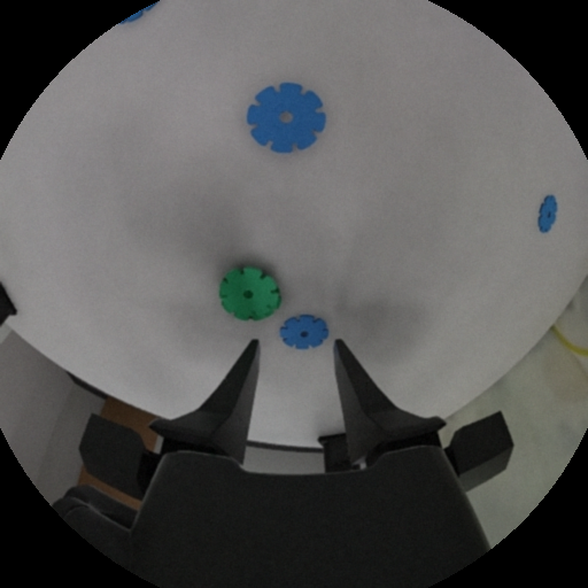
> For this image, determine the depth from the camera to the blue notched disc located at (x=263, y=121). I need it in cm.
7.3
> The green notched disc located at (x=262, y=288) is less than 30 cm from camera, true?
yes
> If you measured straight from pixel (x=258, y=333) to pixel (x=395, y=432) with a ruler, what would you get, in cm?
11.0
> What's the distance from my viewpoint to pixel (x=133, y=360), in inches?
7.2
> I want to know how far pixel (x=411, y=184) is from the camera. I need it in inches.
3.5
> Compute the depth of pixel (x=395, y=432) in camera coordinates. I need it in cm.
6.1
